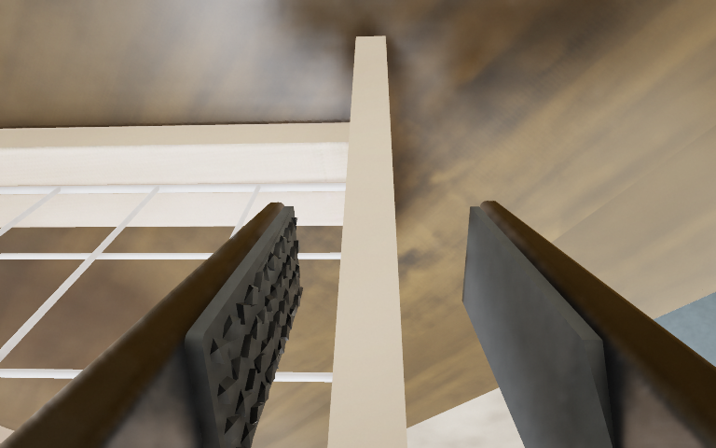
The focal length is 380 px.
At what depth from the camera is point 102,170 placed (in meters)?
0.180

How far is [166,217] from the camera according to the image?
0.195 m

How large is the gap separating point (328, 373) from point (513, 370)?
0.055 meters

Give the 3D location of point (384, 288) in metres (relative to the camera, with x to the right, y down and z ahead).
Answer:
(0.006, 0.014, 0.080)

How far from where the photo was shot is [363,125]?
0.120m

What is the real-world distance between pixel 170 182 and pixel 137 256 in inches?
2.05

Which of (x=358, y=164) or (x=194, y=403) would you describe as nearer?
(x=194, y=403)

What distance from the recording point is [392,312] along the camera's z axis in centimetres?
7.7

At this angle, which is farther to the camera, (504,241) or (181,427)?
(504,241)

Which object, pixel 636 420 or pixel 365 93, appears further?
pixel 365 93

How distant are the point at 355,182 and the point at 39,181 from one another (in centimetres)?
17.7

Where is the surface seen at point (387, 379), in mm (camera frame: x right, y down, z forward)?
(5, 28, 68)

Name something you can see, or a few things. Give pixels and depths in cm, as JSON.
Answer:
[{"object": "white wire grid panel", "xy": [234, 188], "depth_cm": 18.1}, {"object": "light wooden stand", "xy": [34, 160], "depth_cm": 17.8}]

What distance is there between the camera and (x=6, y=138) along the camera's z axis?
0.184 m

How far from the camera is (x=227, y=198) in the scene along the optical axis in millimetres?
187

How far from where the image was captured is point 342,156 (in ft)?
0.563

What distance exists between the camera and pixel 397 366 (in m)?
0.070

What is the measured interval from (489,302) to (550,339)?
24 millimetres
